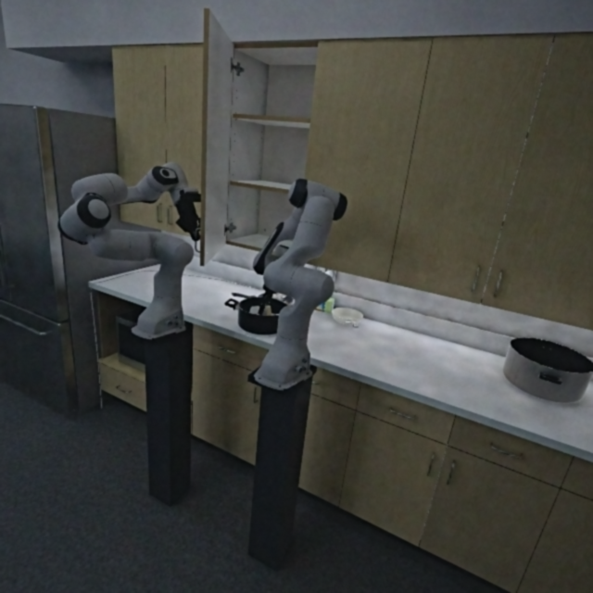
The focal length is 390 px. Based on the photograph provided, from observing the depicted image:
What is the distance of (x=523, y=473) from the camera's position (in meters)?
1.426

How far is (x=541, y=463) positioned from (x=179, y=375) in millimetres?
1441

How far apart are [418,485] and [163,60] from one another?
7.537 ft

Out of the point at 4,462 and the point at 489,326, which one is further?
the point at 4,462

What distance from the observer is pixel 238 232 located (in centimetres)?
215.7

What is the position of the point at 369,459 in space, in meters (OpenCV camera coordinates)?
(0.318, 0.710, 1.721)

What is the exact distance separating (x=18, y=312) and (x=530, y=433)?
2.693 metres

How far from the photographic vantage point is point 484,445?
1466mm

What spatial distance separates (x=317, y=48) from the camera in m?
1.637

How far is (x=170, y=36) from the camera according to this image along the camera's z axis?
188.2cm

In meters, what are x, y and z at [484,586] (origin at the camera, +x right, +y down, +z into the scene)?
(0.811, 1.256, 1.704)

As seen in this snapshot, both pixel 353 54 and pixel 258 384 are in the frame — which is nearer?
pixel 258 384

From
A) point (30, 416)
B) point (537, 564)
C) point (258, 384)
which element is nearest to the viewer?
point (258, 384)

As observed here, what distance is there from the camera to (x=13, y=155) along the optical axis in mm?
1992

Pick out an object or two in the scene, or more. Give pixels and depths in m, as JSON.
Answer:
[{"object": "cabinet door", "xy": [377, 74], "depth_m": 1.515}, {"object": "grey stock pot", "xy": [536, 372], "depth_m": 1.531}]

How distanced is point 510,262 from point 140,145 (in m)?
1.926

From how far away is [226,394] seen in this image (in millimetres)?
2029

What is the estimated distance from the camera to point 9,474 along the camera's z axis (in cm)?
200.4
